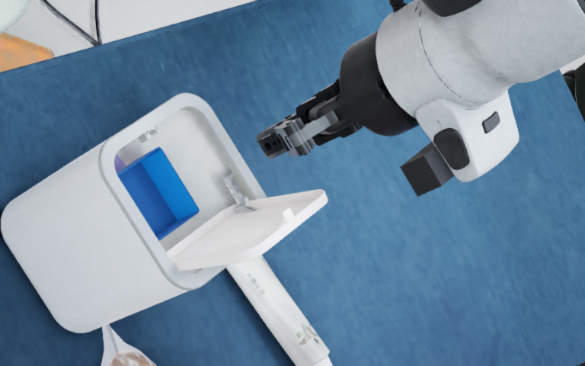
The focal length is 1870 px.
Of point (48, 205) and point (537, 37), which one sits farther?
point (48, 205)

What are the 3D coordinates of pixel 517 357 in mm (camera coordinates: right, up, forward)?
(238, -185, 1979)

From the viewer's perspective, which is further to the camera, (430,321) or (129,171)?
(430,321)

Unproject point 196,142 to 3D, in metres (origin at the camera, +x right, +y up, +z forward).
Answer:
(-0.082, 0.034, 1.602)

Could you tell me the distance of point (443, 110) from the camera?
1302 millimetres

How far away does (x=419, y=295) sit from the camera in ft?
6.275

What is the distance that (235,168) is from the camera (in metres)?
1.577

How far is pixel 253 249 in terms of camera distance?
1.447 meters

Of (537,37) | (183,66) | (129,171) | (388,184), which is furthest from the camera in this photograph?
(388,184)

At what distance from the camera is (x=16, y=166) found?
5.369ft

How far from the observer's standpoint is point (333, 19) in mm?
1964

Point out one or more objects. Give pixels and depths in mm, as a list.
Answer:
- white bin (129,273): 1515 mm

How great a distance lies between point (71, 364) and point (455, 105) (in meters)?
0.478

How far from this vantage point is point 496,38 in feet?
4.072

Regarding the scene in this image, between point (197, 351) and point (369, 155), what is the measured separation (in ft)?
1.111

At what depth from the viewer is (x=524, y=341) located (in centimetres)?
199.4

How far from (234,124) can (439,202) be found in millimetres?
274

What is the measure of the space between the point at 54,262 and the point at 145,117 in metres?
0.149
